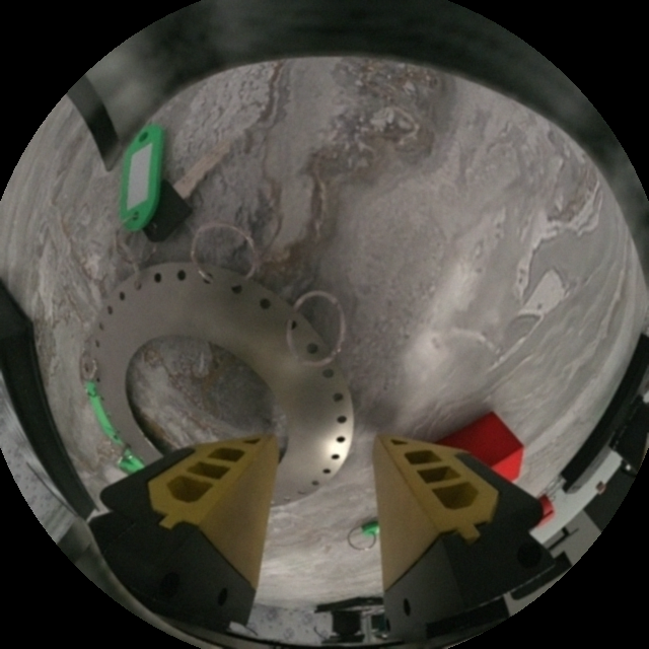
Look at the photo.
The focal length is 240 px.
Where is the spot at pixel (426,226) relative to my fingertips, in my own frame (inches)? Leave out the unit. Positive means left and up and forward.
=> (-1, 3, 0)
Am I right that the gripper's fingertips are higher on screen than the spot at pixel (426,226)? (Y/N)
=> N
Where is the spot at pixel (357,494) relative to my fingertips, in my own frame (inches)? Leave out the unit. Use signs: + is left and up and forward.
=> (-1, -2, 0)
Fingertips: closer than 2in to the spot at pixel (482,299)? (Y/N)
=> N
